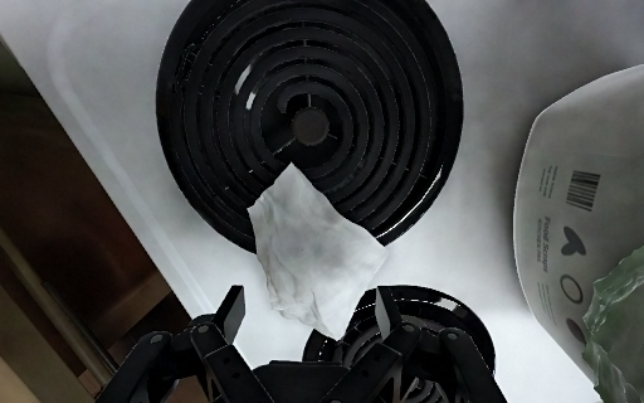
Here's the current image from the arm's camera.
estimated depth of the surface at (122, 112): 22.8 cm.
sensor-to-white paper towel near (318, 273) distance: 20.5 cm.
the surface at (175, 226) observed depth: 25.1 cm.
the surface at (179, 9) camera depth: 20.9 cm.
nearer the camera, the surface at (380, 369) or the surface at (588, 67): The surface at (380, 369).
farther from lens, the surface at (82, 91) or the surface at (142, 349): The surface at (82, 91).
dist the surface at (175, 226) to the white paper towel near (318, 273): 14.1 cm.
